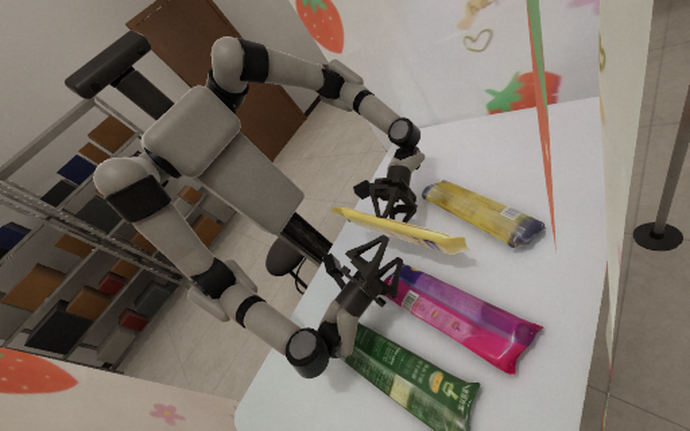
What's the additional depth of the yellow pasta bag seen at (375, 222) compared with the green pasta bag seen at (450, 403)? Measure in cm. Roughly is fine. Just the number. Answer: 15
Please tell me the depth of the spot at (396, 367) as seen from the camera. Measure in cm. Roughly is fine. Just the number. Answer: 48
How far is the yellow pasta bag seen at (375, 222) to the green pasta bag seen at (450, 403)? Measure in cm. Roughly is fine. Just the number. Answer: 33
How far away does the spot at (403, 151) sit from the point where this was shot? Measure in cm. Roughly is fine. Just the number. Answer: 64
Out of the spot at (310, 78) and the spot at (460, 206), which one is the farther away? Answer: spot at (310, 78)
